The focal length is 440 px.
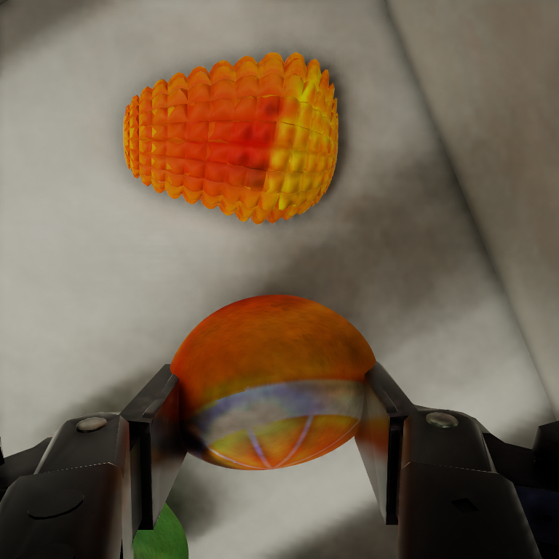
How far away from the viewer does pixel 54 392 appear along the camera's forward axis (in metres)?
0.161

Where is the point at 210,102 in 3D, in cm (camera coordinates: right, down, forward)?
(-1.9, -5.0, 12.3)

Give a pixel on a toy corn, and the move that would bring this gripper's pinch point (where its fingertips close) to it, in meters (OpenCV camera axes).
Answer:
(247,153), offset (-0.007, -0.068, 0.006)

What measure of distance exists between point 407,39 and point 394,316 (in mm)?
93

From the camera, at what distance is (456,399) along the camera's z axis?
0.585ft

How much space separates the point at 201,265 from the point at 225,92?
58 mm

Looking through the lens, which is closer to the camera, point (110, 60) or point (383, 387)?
point (383, 387)

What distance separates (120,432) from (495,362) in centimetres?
15.4

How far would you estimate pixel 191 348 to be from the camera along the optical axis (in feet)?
0.343

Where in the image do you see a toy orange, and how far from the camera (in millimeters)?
(252,377), 94 millimeters

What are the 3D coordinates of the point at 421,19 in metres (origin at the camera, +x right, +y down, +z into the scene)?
(0.040, -0.072, 0.122)

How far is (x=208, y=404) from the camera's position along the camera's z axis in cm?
9.7

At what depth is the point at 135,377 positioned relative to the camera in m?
0.162

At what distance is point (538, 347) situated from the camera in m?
0.165

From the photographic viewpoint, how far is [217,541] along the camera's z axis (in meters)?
0.186

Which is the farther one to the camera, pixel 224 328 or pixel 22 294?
pixel 22 294

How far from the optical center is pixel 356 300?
0.162 metres

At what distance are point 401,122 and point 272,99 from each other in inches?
1.95

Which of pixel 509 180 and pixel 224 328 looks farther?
pixel 509 180
